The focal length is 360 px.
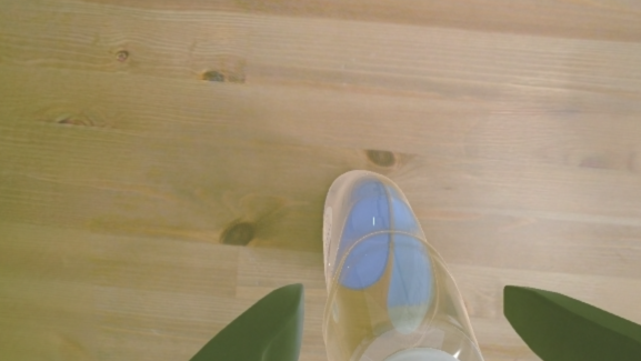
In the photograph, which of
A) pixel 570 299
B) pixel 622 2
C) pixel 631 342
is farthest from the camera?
pixel 622 2

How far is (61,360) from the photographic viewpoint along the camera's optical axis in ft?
1.07

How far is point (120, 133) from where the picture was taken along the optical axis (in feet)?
1.01

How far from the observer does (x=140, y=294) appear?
1.051 feet

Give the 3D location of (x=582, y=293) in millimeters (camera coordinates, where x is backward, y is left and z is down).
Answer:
(-314, -228, 98)

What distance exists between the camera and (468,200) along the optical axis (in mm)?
308

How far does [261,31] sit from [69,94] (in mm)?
173

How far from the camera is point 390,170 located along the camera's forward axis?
30.7cm

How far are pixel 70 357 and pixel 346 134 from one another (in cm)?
31.7

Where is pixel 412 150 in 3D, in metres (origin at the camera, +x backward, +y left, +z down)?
(-0.305, -0.078, -0.026)

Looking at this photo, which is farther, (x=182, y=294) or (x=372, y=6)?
(x=182, y=294)

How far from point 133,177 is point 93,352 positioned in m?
0.16

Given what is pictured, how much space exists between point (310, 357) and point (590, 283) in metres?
0.25

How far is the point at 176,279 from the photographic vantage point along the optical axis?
31.9 centimetres

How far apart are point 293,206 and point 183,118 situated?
120 mm

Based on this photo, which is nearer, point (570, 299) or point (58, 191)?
point (570, 299)

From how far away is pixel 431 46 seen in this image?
0.975ft

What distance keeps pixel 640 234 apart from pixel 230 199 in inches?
13.93

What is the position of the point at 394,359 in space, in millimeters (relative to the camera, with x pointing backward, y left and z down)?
(-90, -18, 44)

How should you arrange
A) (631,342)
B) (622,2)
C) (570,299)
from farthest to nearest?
(622,2) → (570,299) → (631,342)

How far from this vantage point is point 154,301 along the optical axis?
1.052 feet

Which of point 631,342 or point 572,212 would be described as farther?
point 572,212

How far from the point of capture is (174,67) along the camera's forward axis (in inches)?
11.89
